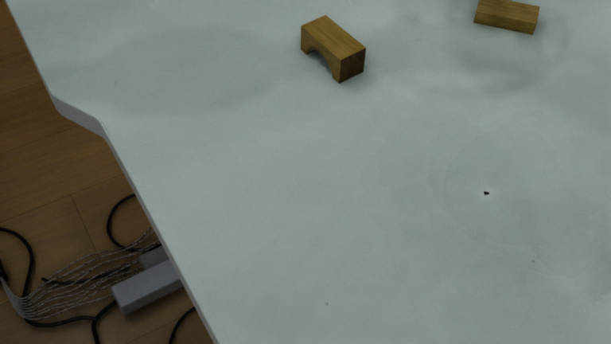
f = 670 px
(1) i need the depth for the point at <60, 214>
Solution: 1.45 m
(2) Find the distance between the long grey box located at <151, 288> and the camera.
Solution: 1.28 m
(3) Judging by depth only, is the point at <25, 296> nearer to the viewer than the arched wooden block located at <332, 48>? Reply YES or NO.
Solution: NO
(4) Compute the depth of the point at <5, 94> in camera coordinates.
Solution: 1.69 m
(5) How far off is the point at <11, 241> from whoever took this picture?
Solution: 1.40 m
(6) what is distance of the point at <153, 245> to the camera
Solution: 1.38 m
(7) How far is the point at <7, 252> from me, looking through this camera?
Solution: 1.38 m
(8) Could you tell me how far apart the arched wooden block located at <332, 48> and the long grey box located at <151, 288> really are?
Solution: 0.84 m
